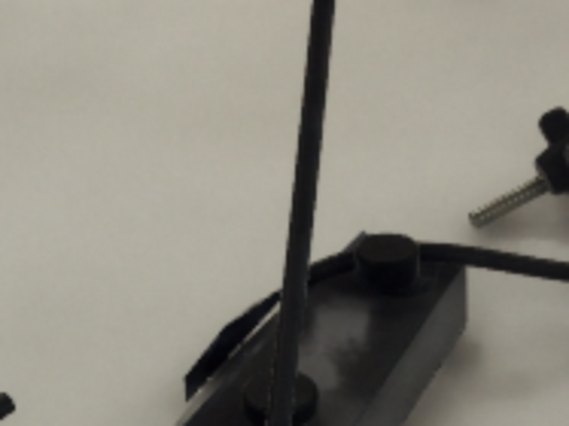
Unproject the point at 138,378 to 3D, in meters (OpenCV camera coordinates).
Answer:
(-0.041, 0.047, 0.394)

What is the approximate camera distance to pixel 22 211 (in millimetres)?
487

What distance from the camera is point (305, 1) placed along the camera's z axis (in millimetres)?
655

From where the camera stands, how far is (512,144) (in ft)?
1.684

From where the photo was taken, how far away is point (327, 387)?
34.7cm

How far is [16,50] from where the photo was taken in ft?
2.037

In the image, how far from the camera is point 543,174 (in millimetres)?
456

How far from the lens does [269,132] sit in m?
0.533

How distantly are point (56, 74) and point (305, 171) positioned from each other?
1.290ft

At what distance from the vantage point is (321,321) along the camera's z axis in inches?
14.68

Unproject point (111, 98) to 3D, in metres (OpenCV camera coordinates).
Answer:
(-0.070, -0.046, 0.569)

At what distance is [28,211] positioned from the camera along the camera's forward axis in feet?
1.596

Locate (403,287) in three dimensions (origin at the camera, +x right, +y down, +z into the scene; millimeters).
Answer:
(32, 20, 378)
